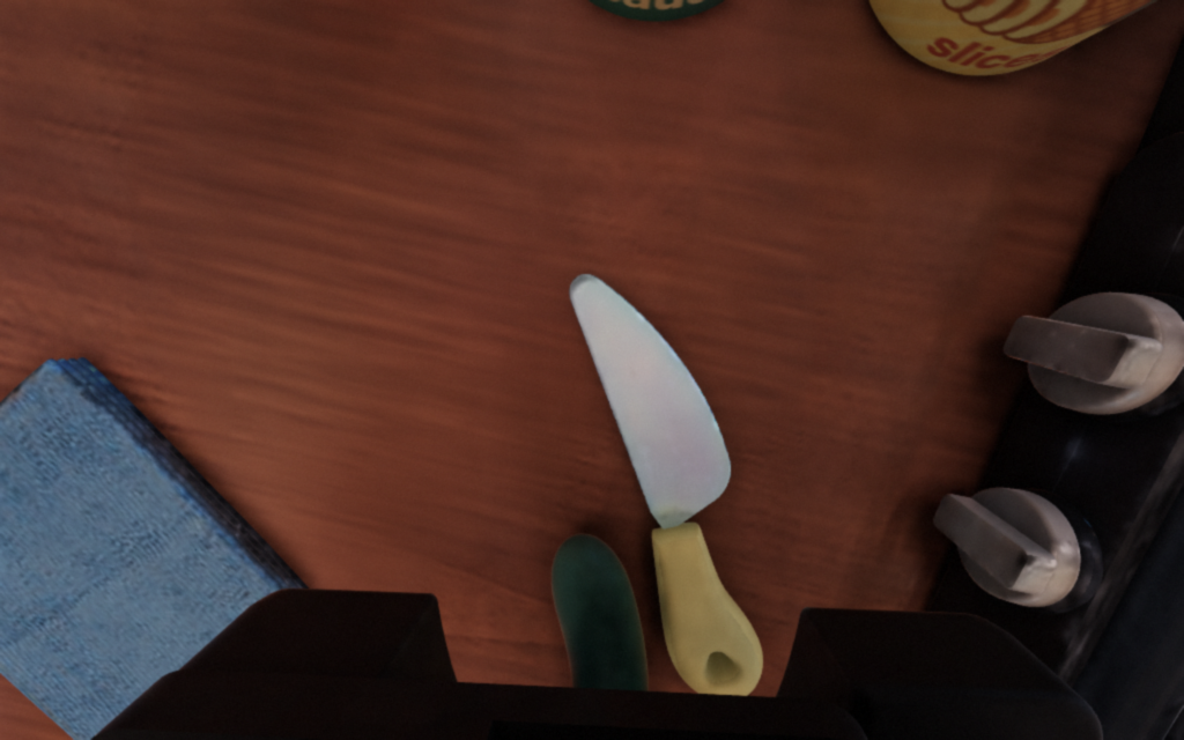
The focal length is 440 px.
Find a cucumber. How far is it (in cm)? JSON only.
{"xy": [614, 657], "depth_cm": 11.7}
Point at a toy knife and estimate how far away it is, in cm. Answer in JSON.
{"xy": [711, 649], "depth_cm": 12.5}
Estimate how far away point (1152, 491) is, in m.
0.087
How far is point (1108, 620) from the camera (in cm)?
9.2
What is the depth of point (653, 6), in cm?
10.0
